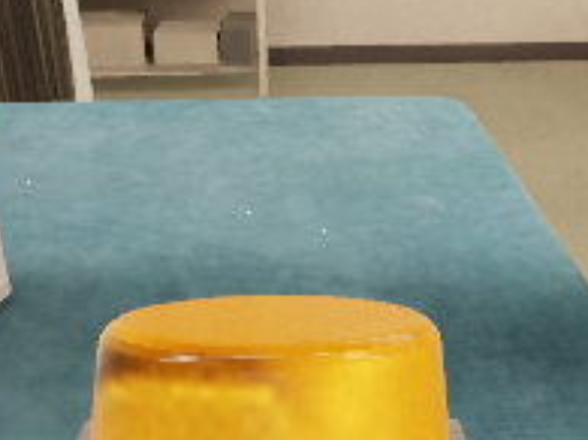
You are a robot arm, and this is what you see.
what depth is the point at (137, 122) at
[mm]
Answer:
About 840 mm from the camera.
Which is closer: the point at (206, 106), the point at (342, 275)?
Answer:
The point at (342, 275).
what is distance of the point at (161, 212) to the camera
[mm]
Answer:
Somewhere near 637 mm.
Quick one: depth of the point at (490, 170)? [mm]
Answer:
708 mm.
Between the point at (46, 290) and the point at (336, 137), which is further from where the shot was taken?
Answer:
The point at (336, 137) is farther.
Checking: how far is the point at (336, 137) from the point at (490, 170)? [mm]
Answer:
It comes to 158 mm.
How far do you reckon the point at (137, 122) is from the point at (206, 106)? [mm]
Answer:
It comes to 82 mm.
